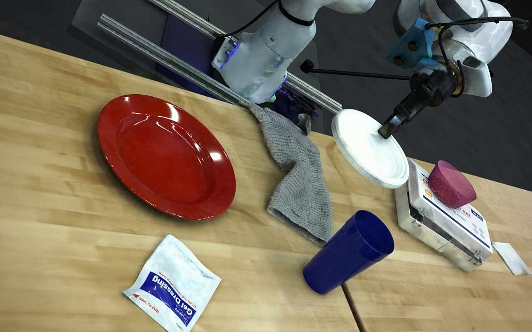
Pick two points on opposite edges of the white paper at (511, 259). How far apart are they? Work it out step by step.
Real size ≈ 9.9 cm
Edge pixels: (499, 242), (523, 274)
Size in pixels = √((523 - 499)² + (274 - 242)²) = 40 px
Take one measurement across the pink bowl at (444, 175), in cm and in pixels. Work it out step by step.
Real size ≈ 10.7 cm
Edge pixels: (433, 169), (467, 203)
Size in pixels = √((467 - 433)² + (203 - 169)²) = 48 px
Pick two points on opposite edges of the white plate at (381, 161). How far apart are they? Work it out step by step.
Real size ≈ 15.4 cm
Edge pixels: (335, 114), (404, 182)
Size in pixels = √((404 - 335)² + (182 - 114)²) = 97 px
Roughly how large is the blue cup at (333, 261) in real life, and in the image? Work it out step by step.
Real size ≈ 16.6 cm
Edge pixels: (305, 282), (384, 224)
Size in pixels = √((384 - 305)² + (282 - 224)²) = 98 px
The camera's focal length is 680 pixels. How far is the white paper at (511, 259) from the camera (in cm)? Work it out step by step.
Distance from the camera = focal length · real size / size in pixels = 680 · 9.9 / 40 = 168.3 cm
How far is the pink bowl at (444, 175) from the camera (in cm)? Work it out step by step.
Distance from the camera = focal length · real size / size in pixels = 680 · 10.7 / 48 = 151.6 cm
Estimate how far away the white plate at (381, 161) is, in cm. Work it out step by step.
Distance from the camera = focal length · real size / size in pixels = 680 · 15.4 / 97 = 108.0 cm
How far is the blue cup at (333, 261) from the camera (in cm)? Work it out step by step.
Distance from the camera = focal length · real size / size in pixels = 680 · 16.6 / 98 = 115.2 cm
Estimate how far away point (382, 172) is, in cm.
108.4
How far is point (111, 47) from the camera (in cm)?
150.1
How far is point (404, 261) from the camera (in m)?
1.41
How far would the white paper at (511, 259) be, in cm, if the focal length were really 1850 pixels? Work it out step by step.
Distance from the camera = focal length · real size / size in pixels = 1850 · 9.9 / 40 = 457.9 cm
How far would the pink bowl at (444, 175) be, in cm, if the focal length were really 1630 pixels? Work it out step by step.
Distance from the camera = focal length · real size / size in pixels = 1630 · 10.7 / 48 = 363.4 cm
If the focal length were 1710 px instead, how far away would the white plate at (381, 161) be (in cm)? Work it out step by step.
Distance from the camera = focal length · real size / size in pixels = 1710 · 15.4 / 97 = 271.5 cm
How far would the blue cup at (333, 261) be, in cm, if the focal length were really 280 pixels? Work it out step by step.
Distance from the camera = focal length · real size / size in pixels = 280 · 16.6 / 98 = 47.4 cm
